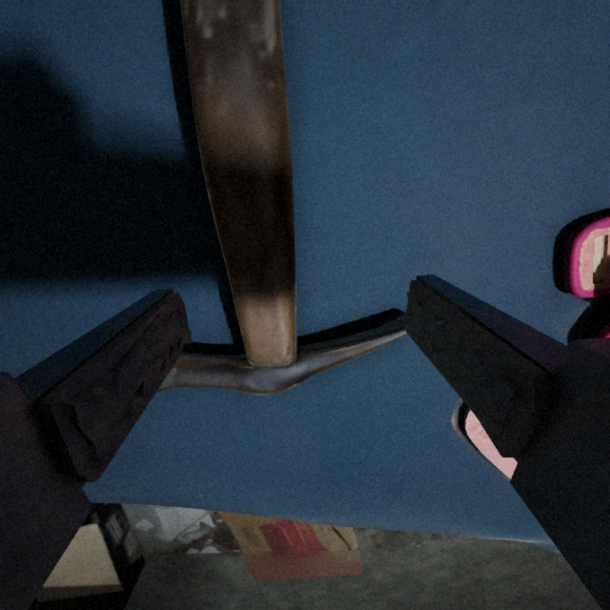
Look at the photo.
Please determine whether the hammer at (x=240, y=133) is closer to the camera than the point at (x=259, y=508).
Yes
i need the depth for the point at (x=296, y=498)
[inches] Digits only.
8.0
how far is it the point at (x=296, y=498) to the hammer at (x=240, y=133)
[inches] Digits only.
9.3
